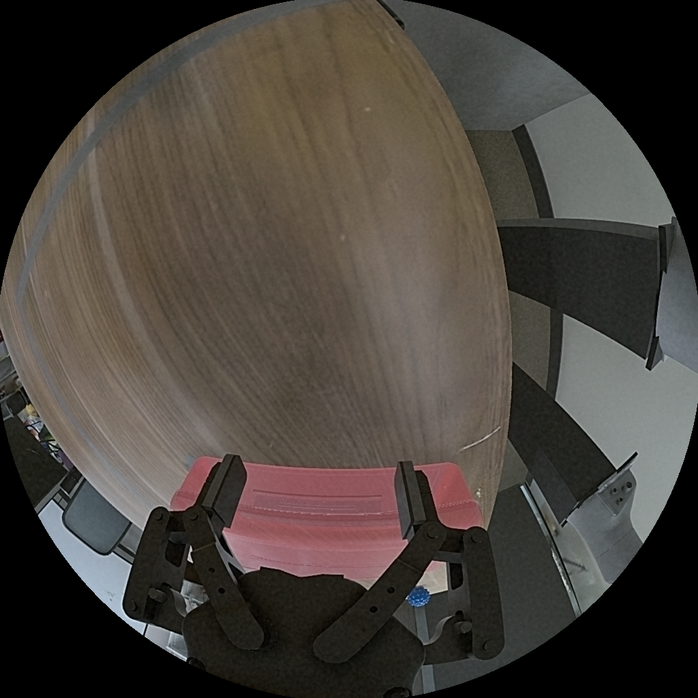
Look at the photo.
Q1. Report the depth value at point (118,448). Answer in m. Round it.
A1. 0.17 metres

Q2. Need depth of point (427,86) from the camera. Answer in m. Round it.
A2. 0.06 metres

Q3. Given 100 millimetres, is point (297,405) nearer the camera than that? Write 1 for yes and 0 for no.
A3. 0

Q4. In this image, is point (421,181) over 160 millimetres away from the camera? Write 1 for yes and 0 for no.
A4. 0

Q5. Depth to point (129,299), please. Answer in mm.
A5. 104 millimetres

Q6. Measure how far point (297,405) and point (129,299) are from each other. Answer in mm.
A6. 125 millimetres

